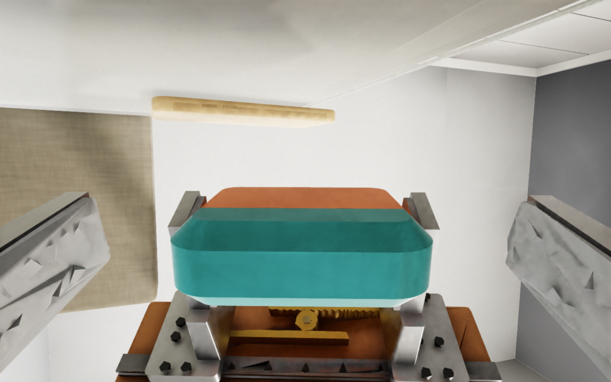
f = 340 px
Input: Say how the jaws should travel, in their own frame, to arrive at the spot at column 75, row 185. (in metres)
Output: 0.257 metres left, 0.102 metres down, 0.275 metres forward
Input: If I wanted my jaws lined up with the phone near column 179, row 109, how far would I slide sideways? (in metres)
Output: 0.095 metres left
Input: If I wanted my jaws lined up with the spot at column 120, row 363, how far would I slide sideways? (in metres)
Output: 0.077 metres left
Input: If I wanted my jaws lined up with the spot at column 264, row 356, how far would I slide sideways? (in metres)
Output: 0.018 metres left
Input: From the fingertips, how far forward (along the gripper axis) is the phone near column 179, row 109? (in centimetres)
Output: approx. 18.4 centimetres
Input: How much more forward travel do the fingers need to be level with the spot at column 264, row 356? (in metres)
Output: approx. 0.043 metres
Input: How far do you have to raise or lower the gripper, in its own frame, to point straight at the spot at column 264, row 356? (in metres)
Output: 0.086 metres down
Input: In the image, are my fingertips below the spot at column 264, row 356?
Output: no
